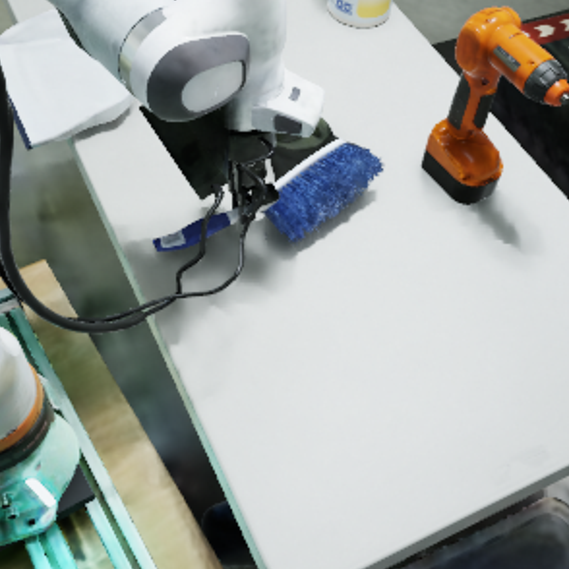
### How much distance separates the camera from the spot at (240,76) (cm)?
75.0 cm

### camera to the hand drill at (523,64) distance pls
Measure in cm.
87.9 cm

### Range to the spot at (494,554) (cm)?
138.7 cm

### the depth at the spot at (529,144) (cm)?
201.0 cm

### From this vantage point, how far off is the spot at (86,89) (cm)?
117.4 cm

